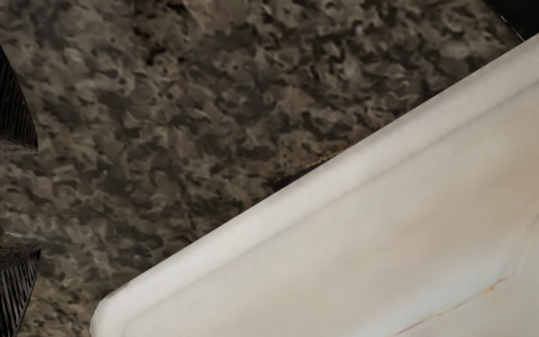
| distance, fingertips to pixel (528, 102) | 19 cm. |
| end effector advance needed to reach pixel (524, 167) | 5 cm. |
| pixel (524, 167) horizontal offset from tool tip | Right 18 cm. |
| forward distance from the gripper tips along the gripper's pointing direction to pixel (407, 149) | 5 cm. |
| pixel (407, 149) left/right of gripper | Right. |
